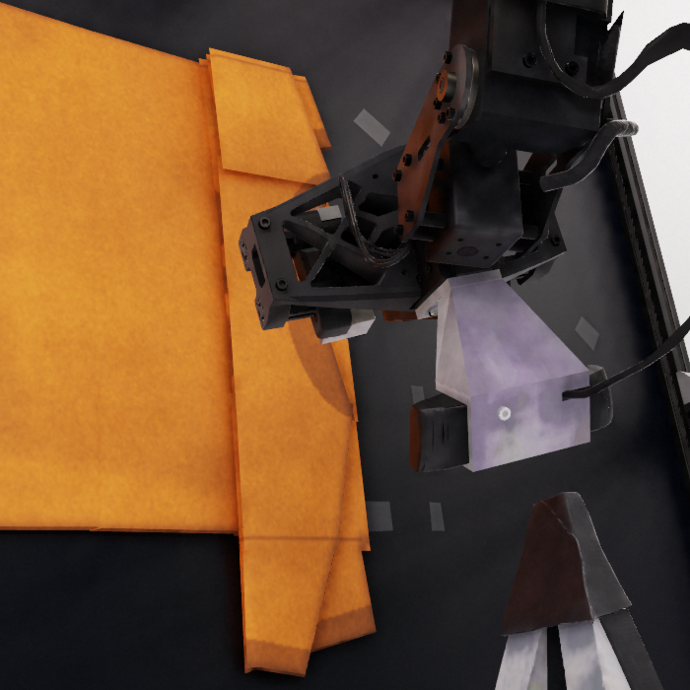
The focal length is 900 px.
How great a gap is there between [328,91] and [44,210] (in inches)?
9.84

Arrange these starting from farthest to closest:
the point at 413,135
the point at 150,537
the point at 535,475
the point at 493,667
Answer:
the point at 535,475 > the point at 493,667 > the point at 150,537 > the point at 413,135

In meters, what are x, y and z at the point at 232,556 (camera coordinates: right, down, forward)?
(-0.062, 0.116, 0.488)

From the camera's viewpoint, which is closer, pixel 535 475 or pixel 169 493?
pixel 169 493

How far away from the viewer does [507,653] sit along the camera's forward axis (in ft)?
0.593

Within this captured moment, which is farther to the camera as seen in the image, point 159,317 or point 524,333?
point 159,317

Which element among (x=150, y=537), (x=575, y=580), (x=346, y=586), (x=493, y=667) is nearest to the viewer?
(x=575, y=580)

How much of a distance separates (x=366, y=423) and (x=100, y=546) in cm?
18.6

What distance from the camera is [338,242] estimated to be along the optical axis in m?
0.395

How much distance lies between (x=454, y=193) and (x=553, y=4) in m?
0.073

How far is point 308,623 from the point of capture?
1.584 ft

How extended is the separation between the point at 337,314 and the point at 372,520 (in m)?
0.175

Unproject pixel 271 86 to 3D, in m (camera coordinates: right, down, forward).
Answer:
(-0.048, -0.172, 0.615)

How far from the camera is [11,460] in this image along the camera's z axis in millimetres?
448

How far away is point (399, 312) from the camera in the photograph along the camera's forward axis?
0.506 meters

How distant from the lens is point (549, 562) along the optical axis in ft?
0.592

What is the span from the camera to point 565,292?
0.720 m

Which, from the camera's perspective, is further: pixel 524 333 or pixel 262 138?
pixel 262 138

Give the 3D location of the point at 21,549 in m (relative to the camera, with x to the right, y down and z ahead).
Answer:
(-0.157, 0.099, 0.437)

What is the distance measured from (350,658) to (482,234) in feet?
0.903

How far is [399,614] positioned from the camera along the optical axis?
524 millimetres

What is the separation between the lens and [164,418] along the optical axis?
0.497m

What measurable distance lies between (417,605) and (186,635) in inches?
5.75
